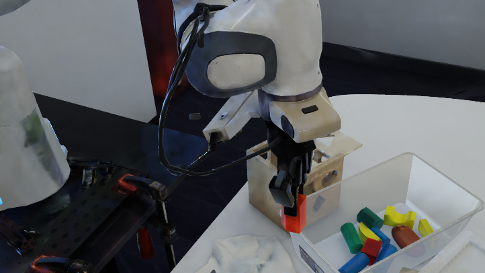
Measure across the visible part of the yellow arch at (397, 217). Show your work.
Real size ~ 6.0 cm
Endpoints: (384, 214), (414, 222)
Size in the image = sqrt((414 - 384)**2 + (222 - 214)**2) = 31 px
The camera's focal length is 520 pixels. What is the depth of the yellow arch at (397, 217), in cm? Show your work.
Distance from the camera = focal length * real size / size in the image = 520 * 6.0 / 31 = 100.6 cm
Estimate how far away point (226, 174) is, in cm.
241.0
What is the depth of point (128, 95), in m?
2.393
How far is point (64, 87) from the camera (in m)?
2.017
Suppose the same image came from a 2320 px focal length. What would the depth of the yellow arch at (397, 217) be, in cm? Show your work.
Distance from the camera = focal length * real size / size in the image = 2320 * 6.0 / 31 = 449.0 cm
